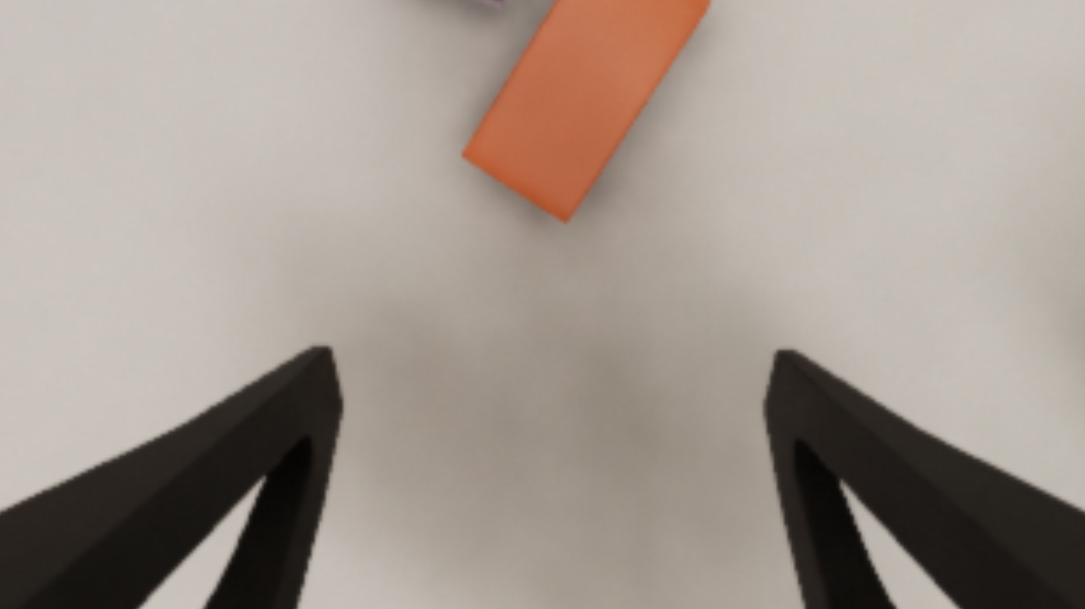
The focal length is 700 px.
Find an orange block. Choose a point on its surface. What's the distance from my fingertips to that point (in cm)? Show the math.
Where the fingertips would meet: at (554, 376), depth: about 11.8 cm
Orange block: at (561, 82), depth: about 15.2 cm
Forward = object depth - fingertip depth = 15.2 - 11.8 = 3.4 cm
Right of the fingertips: about 0.1 cm
Down from the fingertips: about -5.9 cm
Total distance = sqrt(forward^2 + right^2 + down^2) = sqrt(3.4^2 + 0.1^2 + (-5.9)^2) = 6.8 cm
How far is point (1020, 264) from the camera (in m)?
0.177
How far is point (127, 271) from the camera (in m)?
0.176
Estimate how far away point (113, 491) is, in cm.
6.7
